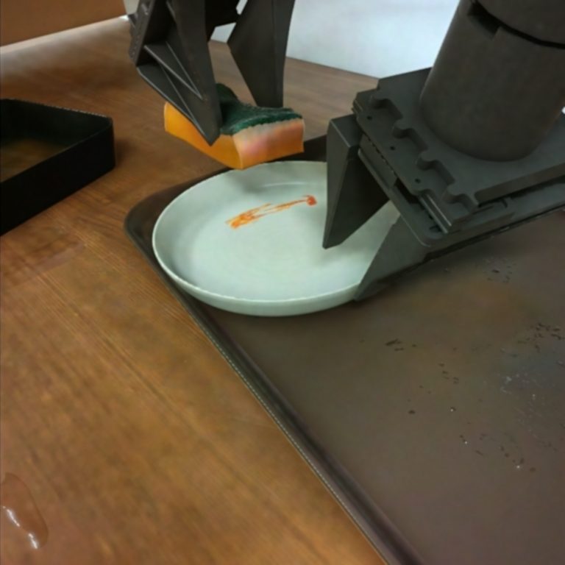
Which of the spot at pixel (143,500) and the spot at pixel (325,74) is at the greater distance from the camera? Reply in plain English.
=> Between the spot at pixel (143,500) and the spot at pixel (325,74), the greater distance from the camera belongs to the spot at pixel (325,74).
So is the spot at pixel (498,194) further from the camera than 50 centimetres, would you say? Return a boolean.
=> false
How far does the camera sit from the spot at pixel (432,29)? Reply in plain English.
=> The spot at pixel (432,29) lies at roughly 62 centimetres from the camera.
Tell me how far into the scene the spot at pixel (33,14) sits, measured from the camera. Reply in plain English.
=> Along the camera's viewing axis, the spot at pixel (33,14) is 96 centimetres out.
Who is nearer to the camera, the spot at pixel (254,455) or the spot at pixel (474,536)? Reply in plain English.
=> Between the spot at pixel (254,455) and the spot at pixel (474,536), the one that comes first in depth is the spot at pixel (474,536).
